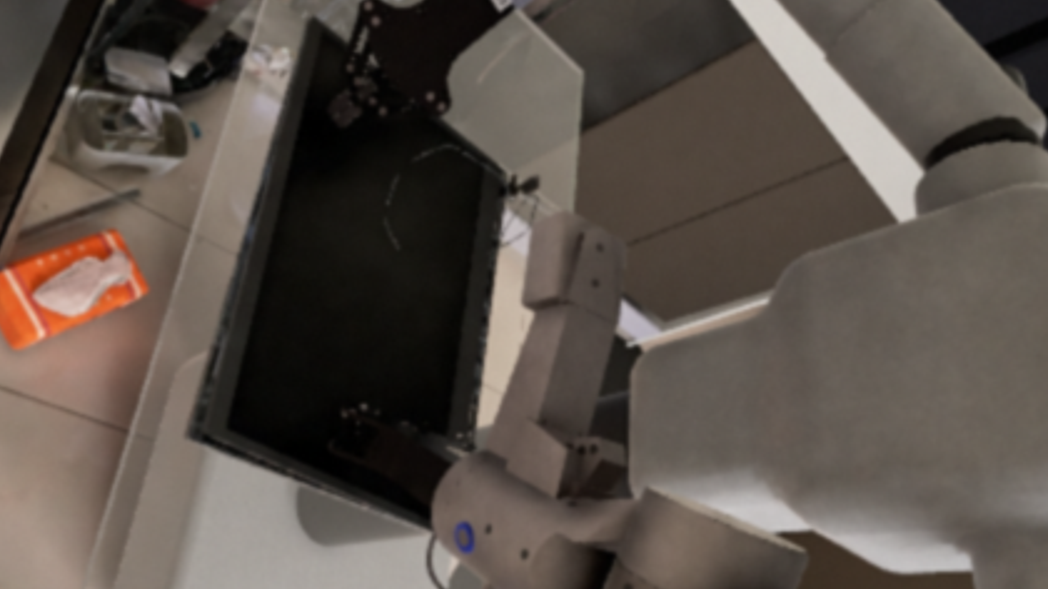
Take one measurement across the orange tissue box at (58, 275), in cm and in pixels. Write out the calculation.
True size ≈ 12.4 cm
Opposite edges: (48, 249), (79, 324)
Size in pixels = √((79 − 48)² + (324 − 249)²) = 81 px
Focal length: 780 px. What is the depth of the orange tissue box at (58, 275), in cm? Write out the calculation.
Depth = focal length × true size / size in pixels = 780 × 12.4 / 81 = 119.4 cm
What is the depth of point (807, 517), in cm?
61.4
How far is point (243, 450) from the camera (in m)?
0.435
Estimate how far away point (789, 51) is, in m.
1.419
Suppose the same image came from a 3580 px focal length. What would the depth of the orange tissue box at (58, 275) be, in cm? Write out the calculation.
Depth = focal length × true size / size in pixels = 3580 × 12.4 / 81 = 548.0 cm
